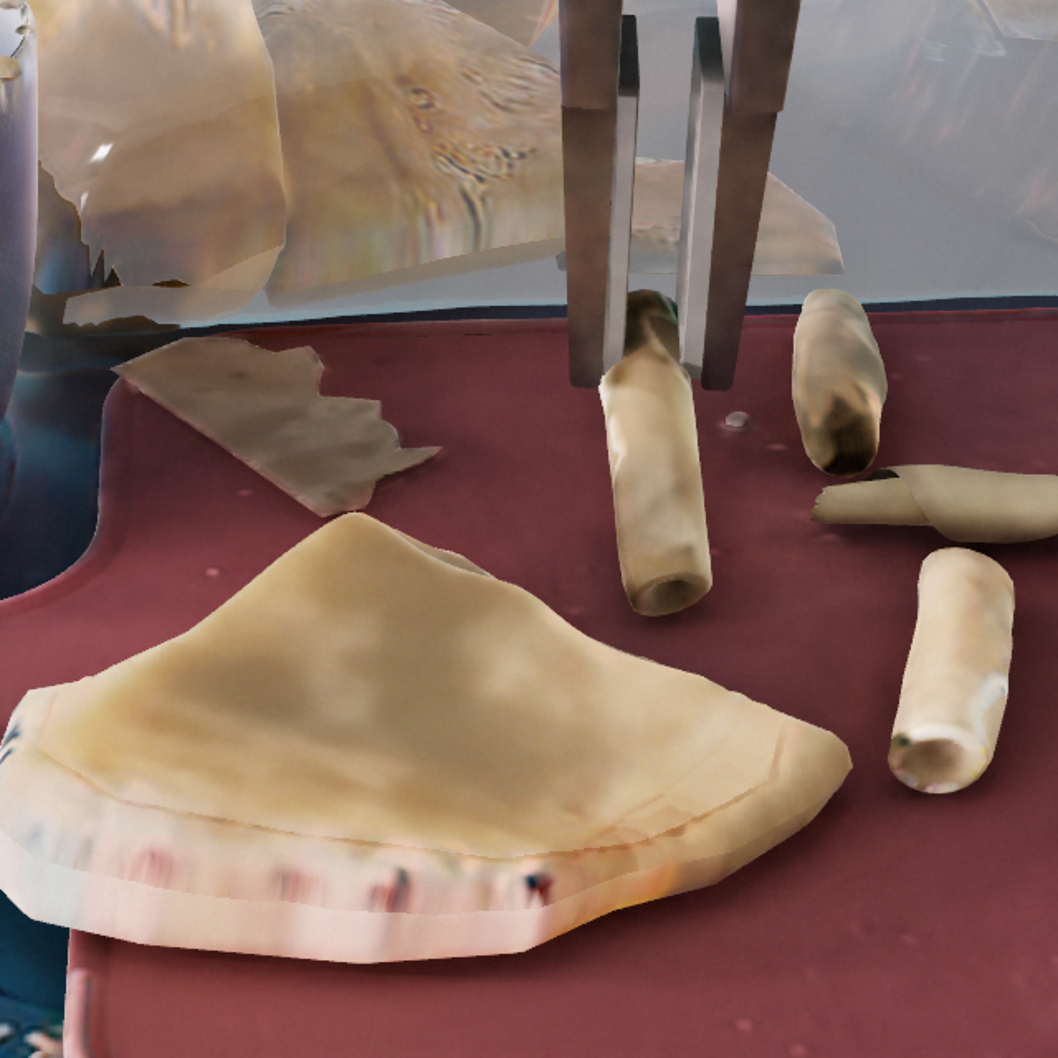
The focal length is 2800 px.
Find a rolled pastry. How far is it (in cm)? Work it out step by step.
Pixel: (665, 445)
Opposite edges: (608, 457), (697, 447)
Size in the image = √((697 - 608)² + (457 - 447)²) = 90 px
True size ≈ 1.2 cm
Distance = focal length × true size / size in the image = 2800 × 1.2 / 90 = 37.3 cm
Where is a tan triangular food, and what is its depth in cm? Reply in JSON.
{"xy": [182, 886], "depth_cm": 29.5}
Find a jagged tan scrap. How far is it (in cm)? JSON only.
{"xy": [352, 447], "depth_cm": 40.4}
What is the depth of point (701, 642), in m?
0.362
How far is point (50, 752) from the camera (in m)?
0.302
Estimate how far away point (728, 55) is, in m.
0.354
